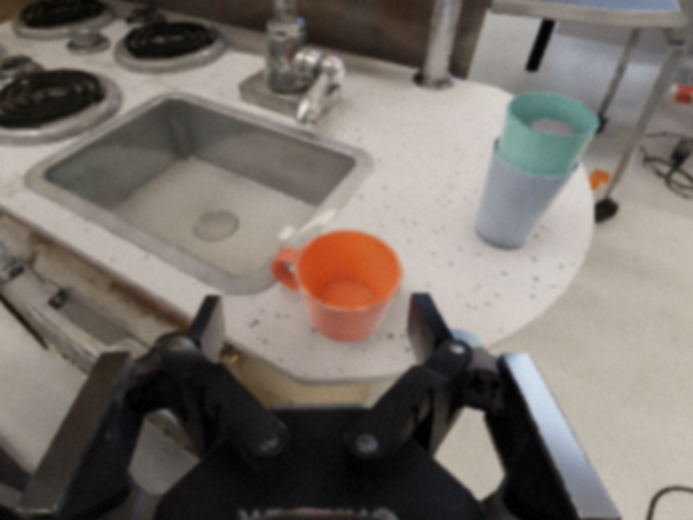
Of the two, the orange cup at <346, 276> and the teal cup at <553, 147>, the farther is the orange cup.
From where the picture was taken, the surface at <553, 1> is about 0.915 metres away.
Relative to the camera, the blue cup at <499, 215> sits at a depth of 0.276 metres.
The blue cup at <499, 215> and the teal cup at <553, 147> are 0.057 metres apart.
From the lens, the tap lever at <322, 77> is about 0.370 metres away.
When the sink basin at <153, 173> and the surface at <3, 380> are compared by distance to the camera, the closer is the sink basin at <153, 173>.
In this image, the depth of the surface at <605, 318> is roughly 0.959 metres.
